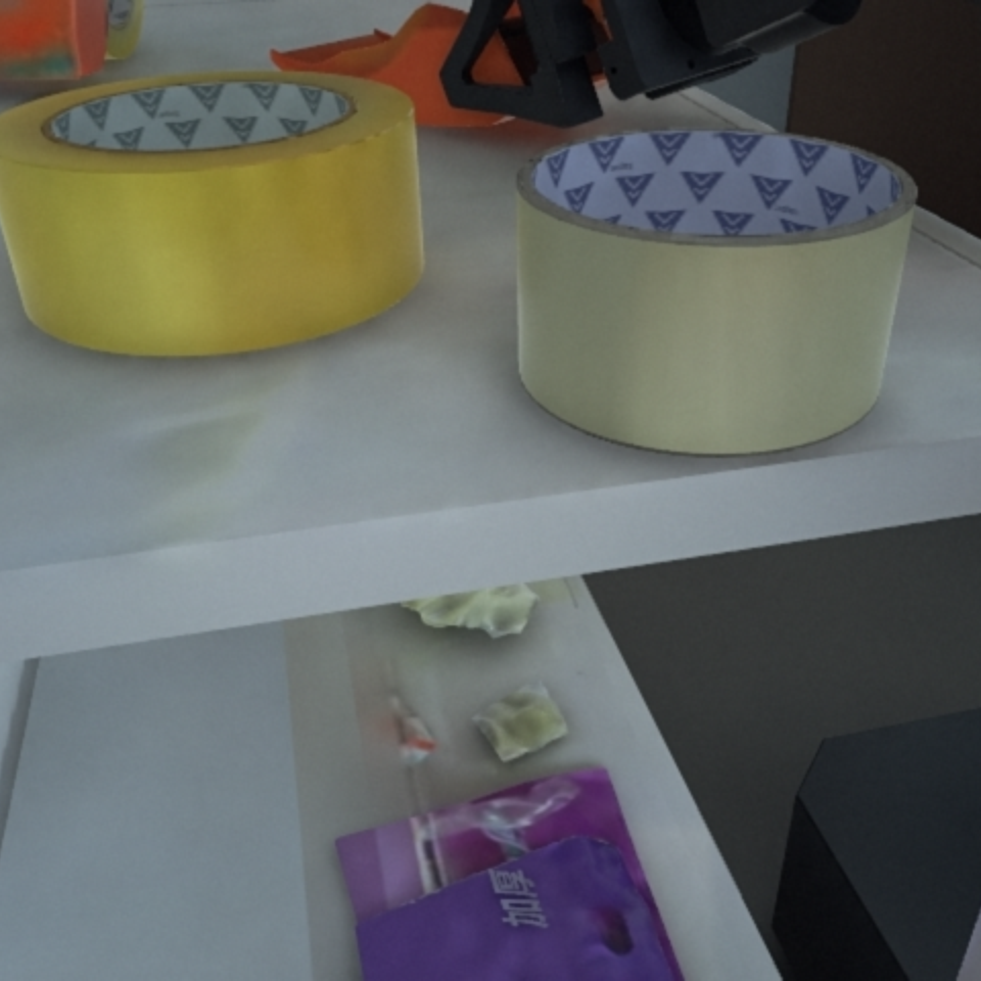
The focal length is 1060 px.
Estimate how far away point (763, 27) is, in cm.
33.2
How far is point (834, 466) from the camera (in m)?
0.214
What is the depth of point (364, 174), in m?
0.257
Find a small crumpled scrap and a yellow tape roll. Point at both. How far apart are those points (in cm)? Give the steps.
Small crumpled scrap: at (511, 716), depth: about 71.3 cm
Yellow tape roll: at (244, 221), depth: about 24.3 cm
Gap across the image: about 22.3 cm
Depth gap = 71.3 - 24.3 = 47.0 cm
Total distance = sqrt(gap across the image^2 + depth gap^2) = sqrt(22.3^2 + 47.0^2) = 52.0 cm
